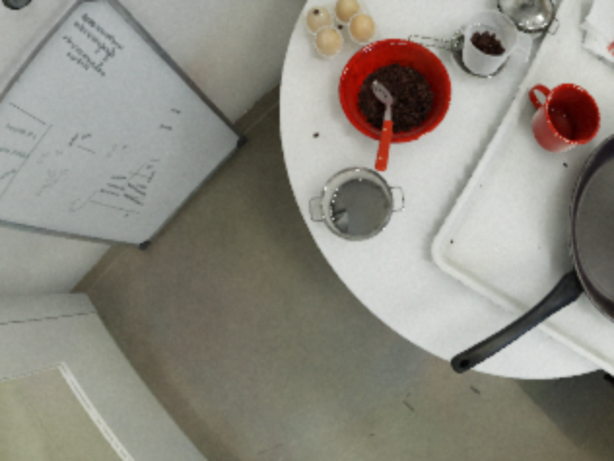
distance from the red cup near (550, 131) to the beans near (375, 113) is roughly 26.0 centimeters
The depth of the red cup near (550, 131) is 49.2 centimeters.
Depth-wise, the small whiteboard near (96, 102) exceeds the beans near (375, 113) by 18.1 centimeters.
